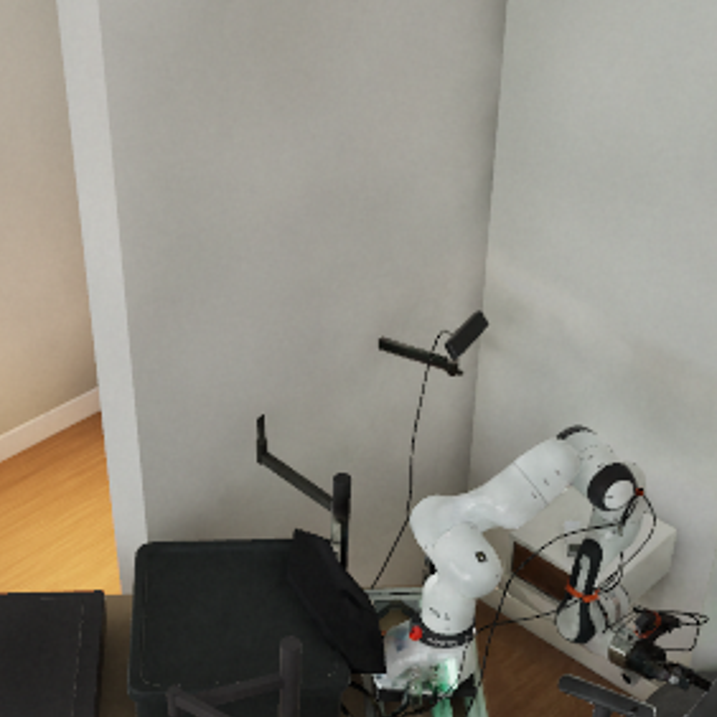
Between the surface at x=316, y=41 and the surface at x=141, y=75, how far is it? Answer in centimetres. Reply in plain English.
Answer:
Taking depth into account, the surface at x=141, y=75 and the surface at x=316, y=41 are 44cm apart.
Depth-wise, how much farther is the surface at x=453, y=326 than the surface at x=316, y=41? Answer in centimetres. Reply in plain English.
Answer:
The depth gap between the surface at x=316, y=41 and the farther surface at x=453, y=326 is 81cm.
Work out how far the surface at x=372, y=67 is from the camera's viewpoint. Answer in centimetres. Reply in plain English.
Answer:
The surface at x=372, y=67 sits 317cm from the camera.
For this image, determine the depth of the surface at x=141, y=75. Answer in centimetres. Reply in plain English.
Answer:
The picture puts the surface at x=141, y=75 at a depth of 272cm.
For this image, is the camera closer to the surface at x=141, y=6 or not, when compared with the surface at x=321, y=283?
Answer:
Yes.
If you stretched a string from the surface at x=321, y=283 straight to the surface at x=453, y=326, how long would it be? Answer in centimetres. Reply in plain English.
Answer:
From the surface at x=321, y=283 to the surface at x=453, y=326 it is 58cm.
